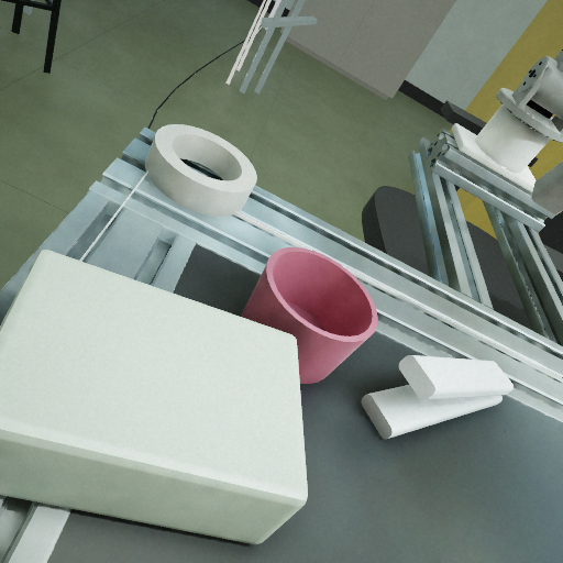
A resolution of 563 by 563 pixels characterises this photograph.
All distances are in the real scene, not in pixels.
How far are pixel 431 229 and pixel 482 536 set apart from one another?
32.1 cm

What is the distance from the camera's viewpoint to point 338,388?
0.841ft

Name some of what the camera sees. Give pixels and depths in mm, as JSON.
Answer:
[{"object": "tape roll", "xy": [202, 191], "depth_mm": 293}, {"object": "pale box", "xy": [205, 441], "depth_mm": 158}, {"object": "white bar", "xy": [440, 393], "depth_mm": 229}]

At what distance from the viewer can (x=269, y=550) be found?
183mm

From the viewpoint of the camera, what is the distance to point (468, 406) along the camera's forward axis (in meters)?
0.28

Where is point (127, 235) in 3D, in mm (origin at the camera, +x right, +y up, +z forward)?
(-75, 22, 261)

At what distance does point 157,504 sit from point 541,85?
1.651 feet

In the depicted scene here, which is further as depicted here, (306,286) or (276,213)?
(276,213)

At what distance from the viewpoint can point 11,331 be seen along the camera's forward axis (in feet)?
0.50

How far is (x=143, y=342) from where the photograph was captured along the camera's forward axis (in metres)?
0.17

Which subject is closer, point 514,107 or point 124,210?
point 124,210

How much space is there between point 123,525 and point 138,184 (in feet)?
0.59

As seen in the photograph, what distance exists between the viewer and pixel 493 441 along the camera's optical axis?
284 millimetres

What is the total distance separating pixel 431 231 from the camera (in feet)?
1.65

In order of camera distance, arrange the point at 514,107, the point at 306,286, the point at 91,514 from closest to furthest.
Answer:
1. the point at 91,514
2. the point at 306,286
3. the point at 514,107

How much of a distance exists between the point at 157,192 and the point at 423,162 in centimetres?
38.0

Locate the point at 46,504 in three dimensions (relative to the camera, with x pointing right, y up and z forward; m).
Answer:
(-0.070, -0.066, 0.159)

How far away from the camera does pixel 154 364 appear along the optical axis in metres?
0.17
